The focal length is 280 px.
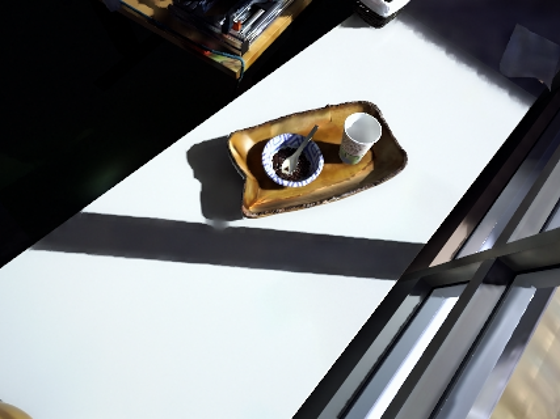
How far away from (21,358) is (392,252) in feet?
2.632

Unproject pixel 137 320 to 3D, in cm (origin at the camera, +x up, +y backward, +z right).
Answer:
(-23.0, -59.7, -29.6)

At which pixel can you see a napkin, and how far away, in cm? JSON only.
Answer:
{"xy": [530, 54], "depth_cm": 93.4}

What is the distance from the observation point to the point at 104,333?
586 millimetres

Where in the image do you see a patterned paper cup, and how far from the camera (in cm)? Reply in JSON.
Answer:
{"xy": [353, 132], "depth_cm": 70.5}

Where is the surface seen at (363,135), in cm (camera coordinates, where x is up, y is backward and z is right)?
(18.7, -69.9, 21.4)

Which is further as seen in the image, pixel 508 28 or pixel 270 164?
pixel 508 28

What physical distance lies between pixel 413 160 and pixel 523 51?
656 millimetres

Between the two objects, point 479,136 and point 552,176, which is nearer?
point 552,176

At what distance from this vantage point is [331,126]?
77.2 cm

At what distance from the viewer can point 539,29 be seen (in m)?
0.987

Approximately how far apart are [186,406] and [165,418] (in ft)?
0.132

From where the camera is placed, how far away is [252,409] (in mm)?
546

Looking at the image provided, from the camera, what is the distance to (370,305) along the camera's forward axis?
62.1 cm

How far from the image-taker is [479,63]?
2.985 ft

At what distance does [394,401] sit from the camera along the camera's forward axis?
538mm

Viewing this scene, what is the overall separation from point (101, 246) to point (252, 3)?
0.834 meters

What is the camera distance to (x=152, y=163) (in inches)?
28.72

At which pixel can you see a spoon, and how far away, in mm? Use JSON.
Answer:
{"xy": [293, 166], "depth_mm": 712}

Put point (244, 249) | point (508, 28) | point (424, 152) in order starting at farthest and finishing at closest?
point (508, 28)
point (424, 152)
point (244, 249)
